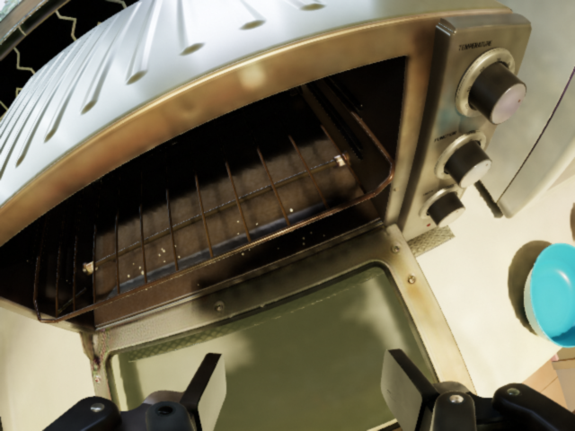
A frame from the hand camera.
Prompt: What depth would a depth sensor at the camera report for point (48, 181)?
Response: ~9.3 cm

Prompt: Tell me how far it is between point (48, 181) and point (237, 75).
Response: ~9.3 cm

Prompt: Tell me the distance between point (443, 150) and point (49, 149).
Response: ~21.3 cm

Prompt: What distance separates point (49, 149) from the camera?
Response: ~9.7 cm

